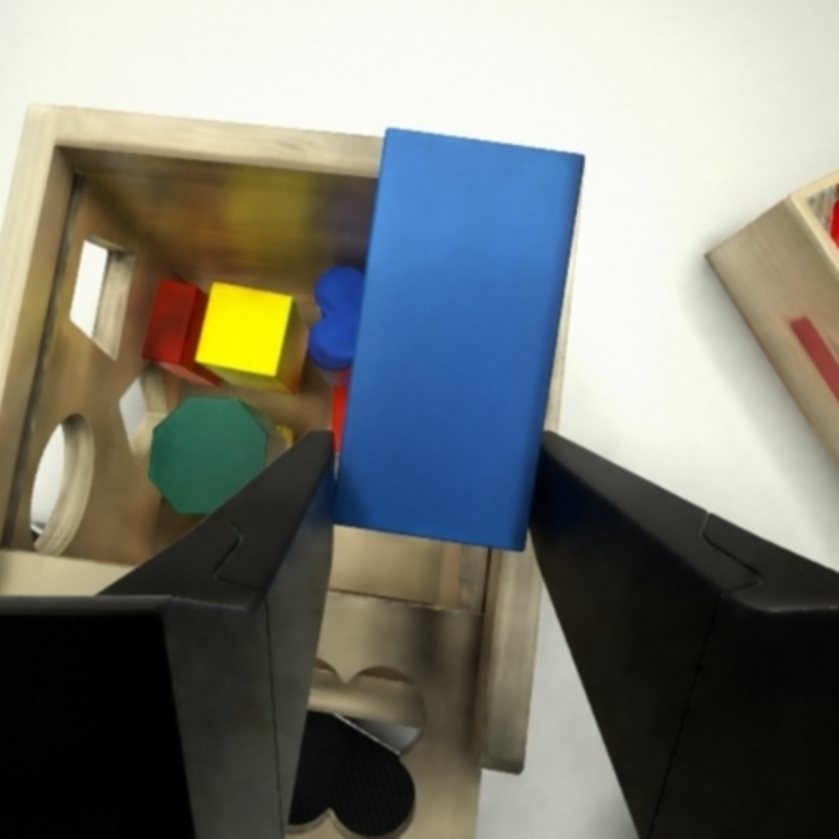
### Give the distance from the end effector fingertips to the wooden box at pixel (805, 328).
22.4cm.

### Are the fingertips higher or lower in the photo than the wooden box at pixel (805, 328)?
Lower.

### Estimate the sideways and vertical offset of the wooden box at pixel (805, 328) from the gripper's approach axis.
16.5cm to the right and 2.7cm down.

